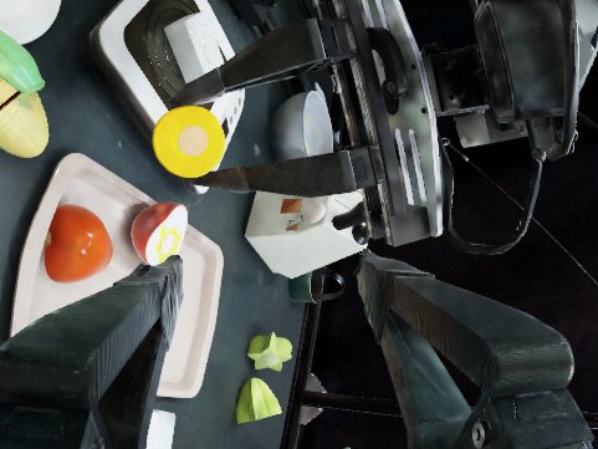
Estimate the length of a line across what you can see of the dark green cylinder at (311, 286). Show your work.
Real span ≈ 7.7 cm
Endpoints: (288, 292), (343, 279)
Span in pixels = sqrt((343 - 288)^2 + (292 - 279)^2) = 57 px
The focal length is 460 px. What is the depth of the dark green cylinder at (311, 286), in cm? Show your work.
Depth = focal length * real span / span in pixels = 460 * 7.7 / 57 = 62.1 cm
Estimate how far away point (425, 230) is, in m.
0.22
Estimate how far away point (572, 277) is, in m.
0.54
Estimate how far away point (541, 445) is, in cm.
6.2
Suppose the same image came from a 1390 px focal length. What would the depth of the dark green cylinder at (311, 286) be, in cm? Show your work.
Depth = focal length * real span / span in pixels = 1390 * 7.7 / 57 = 187.8 cm
